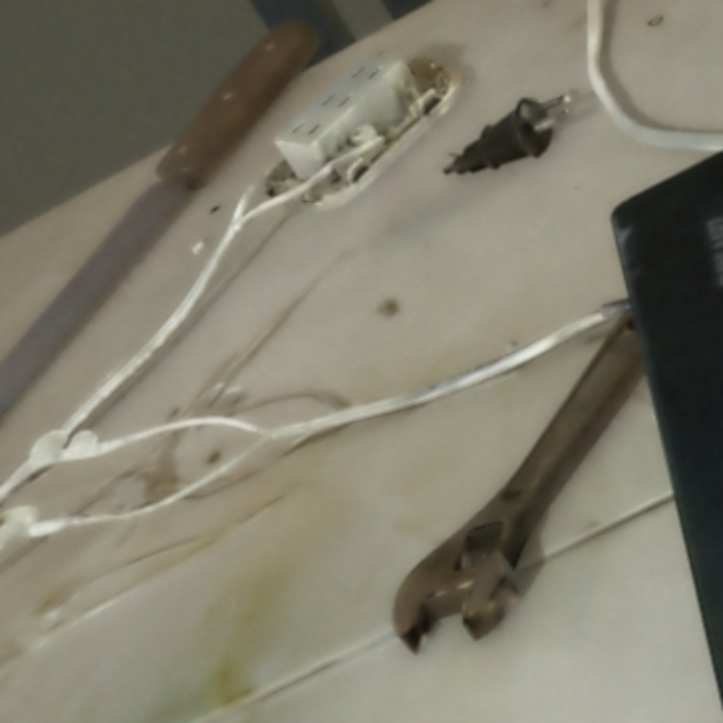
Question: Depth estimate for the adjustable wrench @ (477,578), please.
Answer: About 0.827 m

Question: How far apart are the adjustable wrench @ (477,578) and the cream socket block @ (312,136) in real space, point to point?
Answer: About 0.366 m

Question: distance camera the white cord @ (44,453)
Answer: About 0.979 m

